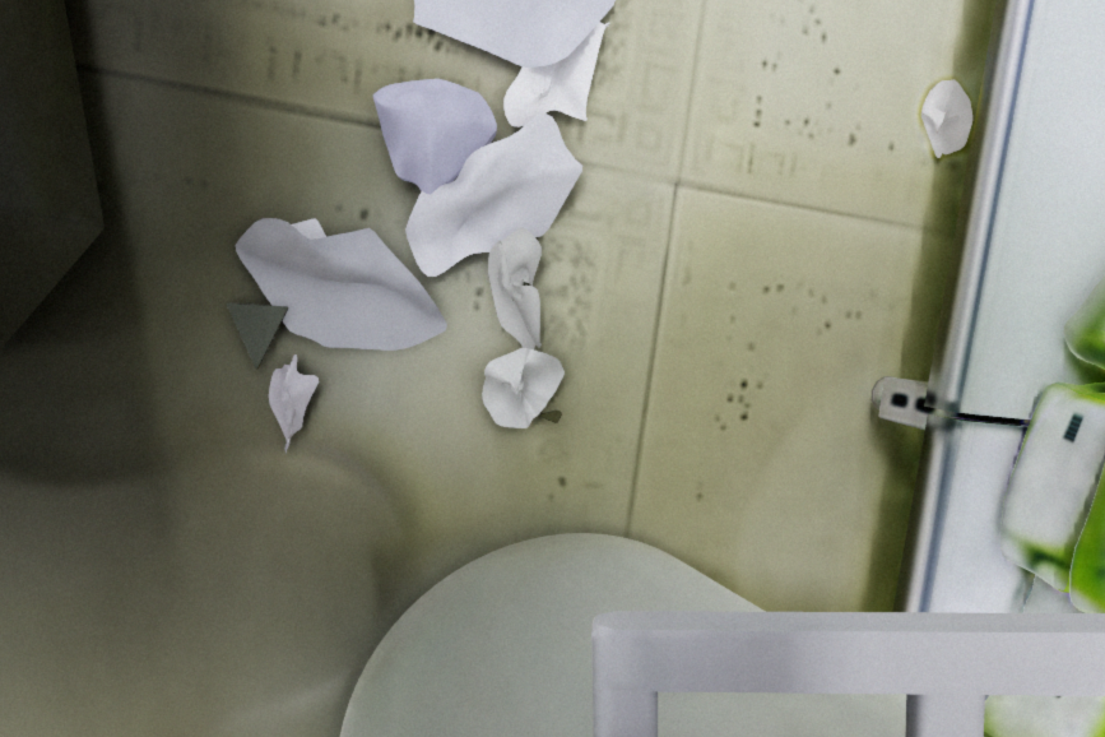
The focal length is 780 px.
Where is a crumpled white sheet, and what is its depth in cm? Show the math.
Position in the image: (456, 214)
Edges: (411, 249), (573, 155)
Size in pixels = sqrt((573 - 411)**2 + (249 - 155)**2) = 187 px
Real size ~ 11.5 cm
Distance = focal length * real size / size in pixels = 780 * 11.5 / 187 = 48.0 cm
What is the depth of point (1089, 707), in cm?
43.7
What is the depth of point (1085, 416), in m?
0.432
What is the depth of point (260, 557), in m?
0.473
